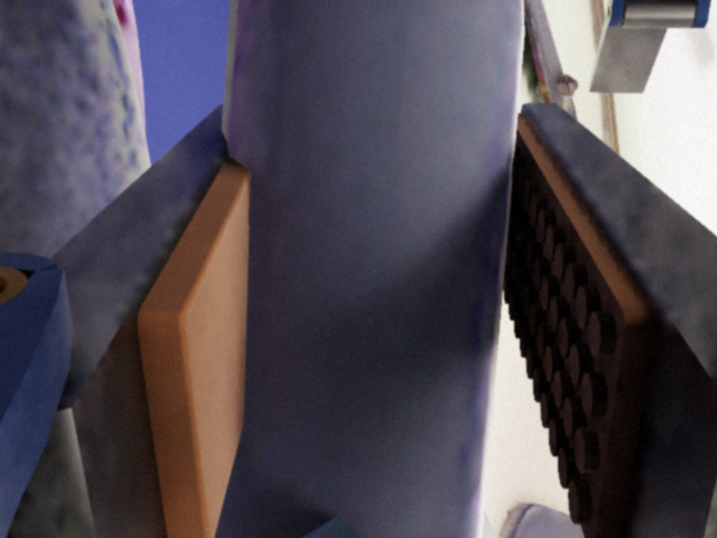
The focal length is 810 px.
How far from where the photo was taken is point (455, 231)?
3.02 inches

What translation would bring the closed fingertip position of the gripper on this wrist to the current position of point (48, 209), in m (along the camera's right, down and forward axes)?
(-0.051, 0.000, 0.022)

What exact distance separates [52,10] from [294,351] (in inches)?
3.34

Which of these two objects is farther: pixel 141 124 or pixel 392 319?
pixel 141 124

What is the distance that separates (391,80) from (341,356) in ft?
0.086

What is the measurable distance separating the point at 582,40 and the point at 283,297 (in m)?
0.453

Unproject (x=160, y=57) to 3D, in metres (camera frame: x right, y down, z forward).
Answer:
(-0.062, -0.066, 0.253)

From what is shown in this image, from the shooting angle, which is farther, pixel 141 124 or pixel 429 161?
pixel 141 124

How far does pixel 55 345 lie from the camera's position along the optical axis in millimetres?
40

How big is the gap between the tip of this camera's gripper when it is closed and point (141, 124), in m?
0.068

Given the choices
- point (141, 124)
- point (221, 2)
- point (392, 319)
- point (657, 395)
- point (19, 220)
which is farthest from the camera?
point (221, 2)

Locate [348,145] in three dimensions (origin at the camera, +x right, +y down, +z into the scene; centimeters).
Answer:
(-0.1, -1.1, 7.4)

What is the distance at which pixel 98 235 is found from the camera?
61 mm

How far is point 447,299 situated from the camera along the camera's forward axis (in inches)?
2.99

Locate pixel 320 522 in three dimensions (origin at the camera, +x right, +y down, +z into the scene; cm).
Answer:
(-0.3, 2.2, 7.1)

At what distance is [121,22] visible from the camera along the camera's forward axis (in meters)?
0.169

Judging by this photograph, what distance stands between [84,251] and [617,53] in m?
0.289

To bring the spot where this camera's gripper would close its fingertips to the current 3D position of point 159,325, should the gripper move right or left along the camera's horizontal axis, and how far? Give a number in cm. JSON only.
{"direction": "left", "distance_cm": 1.6}

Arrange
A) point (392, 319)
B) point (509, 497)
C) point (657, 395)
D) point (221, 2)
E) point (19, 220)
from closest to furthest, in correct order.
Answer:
point (657, 395)
point (392, 319)
point (19, 220)
point (221, 2)
point (509, 497)

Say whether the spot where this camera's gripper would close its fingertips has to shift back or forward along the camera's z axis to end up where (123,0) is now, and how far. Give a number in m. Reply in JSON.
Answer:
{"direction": "forward", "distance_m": 0.070}

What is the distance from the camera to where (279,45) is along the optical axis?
0.258ft

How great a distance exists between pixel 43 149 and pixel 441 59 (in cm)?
7.4

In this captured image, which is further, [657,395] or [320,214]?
[320,214]

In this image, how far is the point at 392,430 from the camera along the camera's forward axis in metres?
0.072

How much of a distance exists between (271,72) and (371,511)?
42 millimetres

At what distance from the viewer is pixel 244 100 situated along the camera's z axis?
8.2 cm

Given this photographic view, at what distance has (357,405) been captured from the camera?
72 mm
